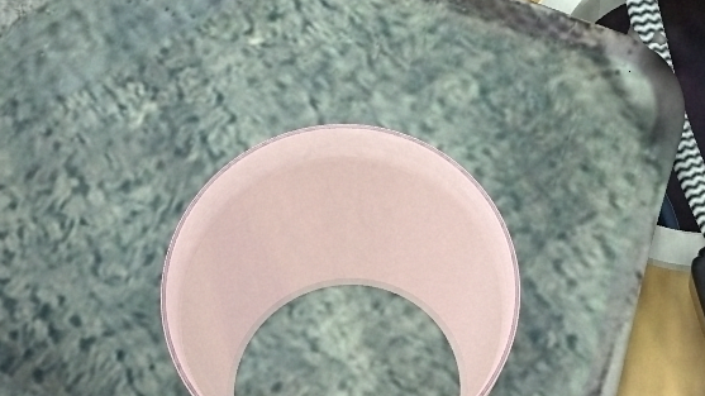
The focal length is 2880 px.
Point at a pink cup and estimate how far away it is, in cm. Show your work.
Location: (333, 222)
Endpoints: (164, 263), (517, 263)
Size in the image = 517 - 164 = 353 px
True size ≈ 7.5 cm
Distance from the camera = focal length × true size / size in the image = 2880 × 7.5 / 353 = 61.2 cm
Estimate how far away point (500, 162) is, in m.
0.694
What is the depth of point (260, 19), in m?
0.713
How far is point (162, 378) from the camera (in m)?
0.678
